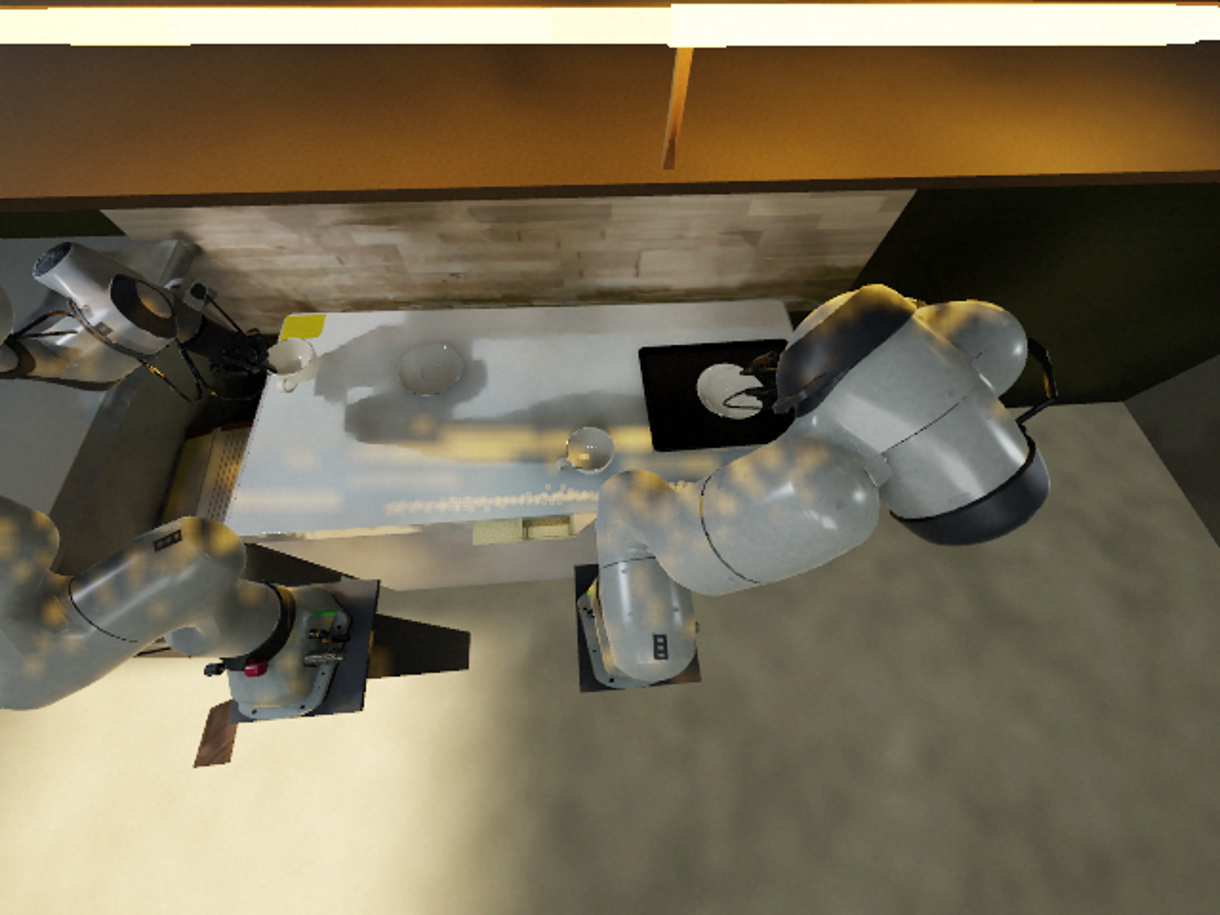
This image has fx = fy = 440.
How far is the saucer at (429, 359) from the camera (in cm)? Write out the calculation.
Real size ≈ 15.0 cm
Opposite edges: (398, 369), (460, 369)
Apparent size = 460 - 398 = 62 px
Distance = focal length * real size / apparent size = 440 * 15.0 / 62 = 106.5 cm
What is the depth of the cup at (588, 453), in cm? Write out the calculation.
Real size ≈ 10.9 cm
Opposite edges: (566, 442), (609, 464)
Apparent size = sqrt((609 - 566)^2 + (464 - 442)^2) = 48 px
Distance = focal length * real size / apparent size = 440 * 10.9 / 48 = 99.9 cm
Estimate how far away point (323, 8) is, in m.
0.421
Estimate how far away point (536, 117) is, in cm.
63.0
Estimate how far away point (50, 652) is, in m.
0.447
